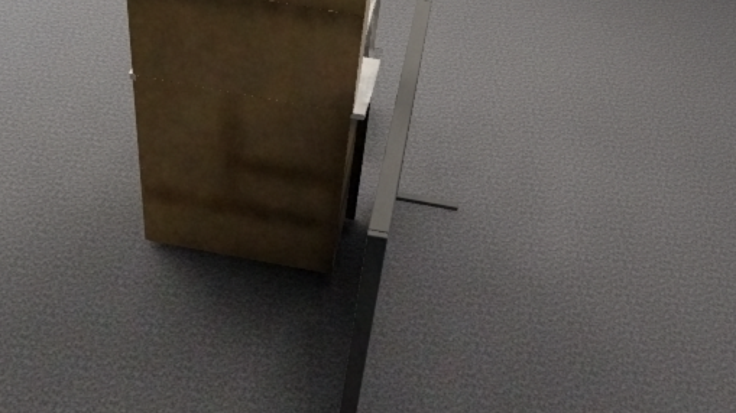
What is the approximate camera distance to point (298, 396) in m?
2.514

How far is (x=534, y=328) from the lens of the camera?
2799 millimetres

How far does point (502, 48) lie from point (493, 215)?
43.79 inches

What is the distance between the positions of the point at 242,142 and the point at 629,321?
1.344m

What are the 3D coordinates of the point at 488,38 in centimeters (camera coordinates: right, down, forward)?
(53.6, -75.3, 403.7)

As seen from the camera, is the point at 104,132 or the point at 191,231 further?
the point at 104,132

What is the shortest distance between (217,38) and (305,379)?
0.980 meters

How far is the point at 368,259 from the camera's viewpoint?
1938 mm

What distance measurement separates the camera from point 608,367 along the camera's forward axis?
106.98 inches

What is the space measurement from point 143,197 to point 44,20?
139.9 centimetres

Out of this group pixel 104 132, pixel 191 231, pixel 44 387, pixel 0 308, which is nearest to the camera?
pixel 44 387

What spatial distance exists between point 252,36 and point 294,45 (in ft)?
0.364

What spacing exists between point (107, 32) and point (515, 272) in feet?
6.508

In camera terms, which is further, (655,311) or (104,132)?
(104,132)

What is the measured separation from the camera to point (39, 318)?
2611 millimetres

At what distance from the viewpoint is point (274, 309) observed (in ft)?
8.975

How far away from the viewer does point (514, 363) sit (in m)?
2.689

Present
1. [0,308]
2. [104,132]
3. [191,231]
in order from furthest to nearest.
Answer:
[104,132]
[191,231]
[0,308]

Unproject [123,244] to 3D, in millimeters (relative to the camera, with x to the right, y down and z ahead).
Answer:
(-780, 122, 2863)

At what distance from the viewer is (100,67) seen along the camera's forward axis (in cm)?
355.3

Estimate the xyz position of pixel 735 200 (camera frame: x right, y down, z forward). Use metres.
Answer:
(1.371, -0.024, 3.381)

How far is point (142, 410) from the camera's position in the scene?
95.35 inches

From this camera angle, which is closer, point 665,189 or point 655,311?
point 655,311
